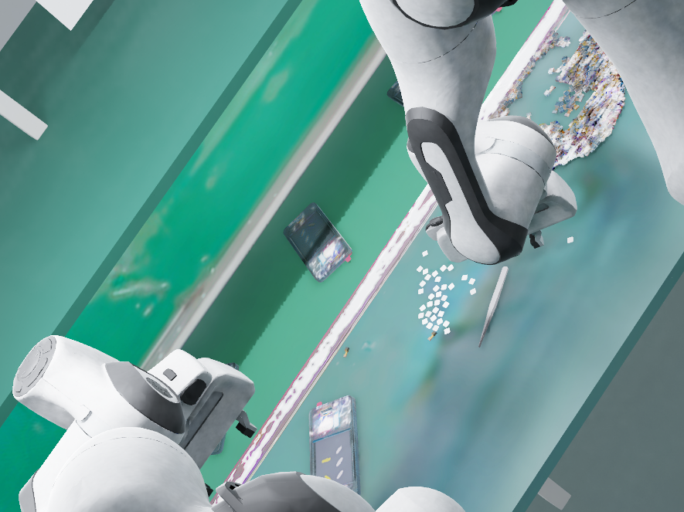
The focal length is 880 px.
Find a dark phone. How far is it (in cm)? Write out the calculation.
Location: (314, 228)
Endpoints: (299, 256), (335, 228)
Apparent span = sqrt((335 - 299)^2 + (256 - 228)^2) = 46 px
Real span ≈ 8.8 cm
Distance from the camera = focal length * real span / apparent span = 880 * 8.8 / 46 = 168.3 cm
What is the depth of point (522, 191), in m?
1.040
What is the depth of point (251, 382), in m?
1.037
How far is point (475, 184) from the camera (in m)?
0.968
